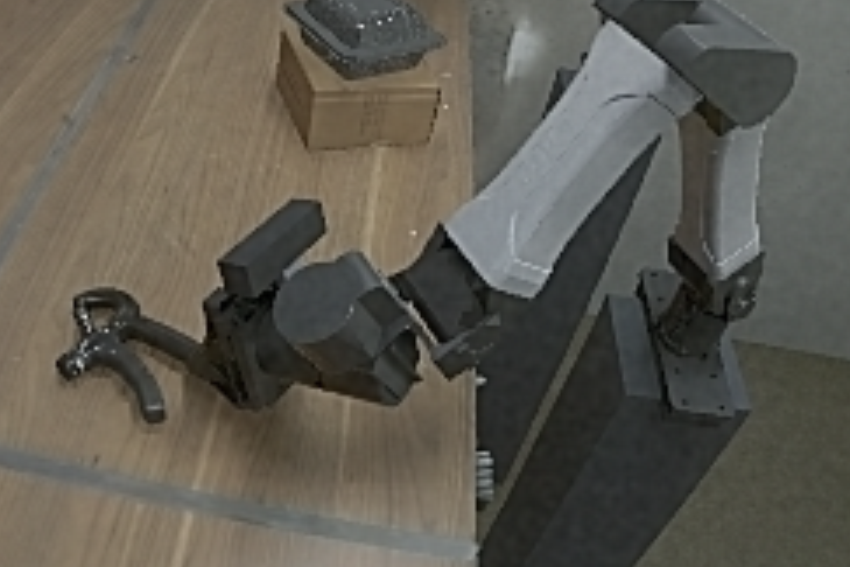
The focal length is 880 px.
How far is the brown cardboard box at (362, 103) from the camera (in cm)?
108.1
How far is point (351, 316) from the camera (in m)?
0.53
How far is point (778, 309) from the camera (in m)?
2.12
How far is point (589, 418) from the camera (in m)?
0.89
